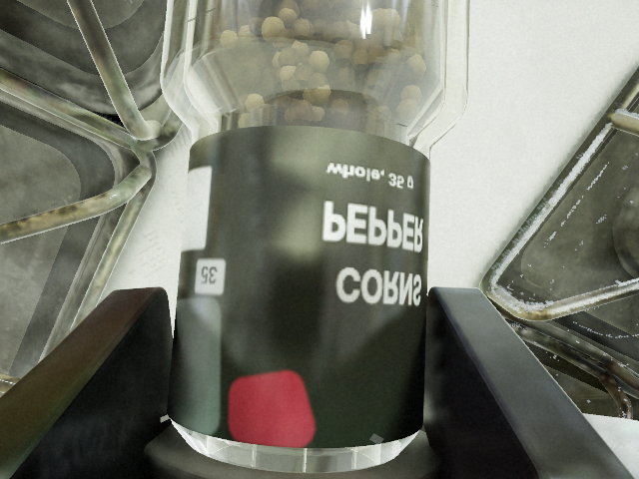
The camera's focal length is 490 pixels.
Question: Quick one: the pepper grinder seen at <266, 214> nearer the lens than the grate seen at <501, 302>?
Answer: yes

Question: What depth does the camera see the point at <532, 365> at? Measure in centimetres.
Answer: about 5 cm

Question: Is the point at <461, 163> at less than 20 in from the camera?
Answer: yes

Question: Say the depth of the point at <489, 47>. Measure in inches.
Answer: about 9 in

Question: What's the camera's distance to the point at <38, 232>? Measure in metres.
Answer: about 0.18 m

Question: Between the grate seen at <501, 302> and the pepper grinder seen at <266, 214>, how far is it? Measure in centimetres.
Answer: about 22 cm

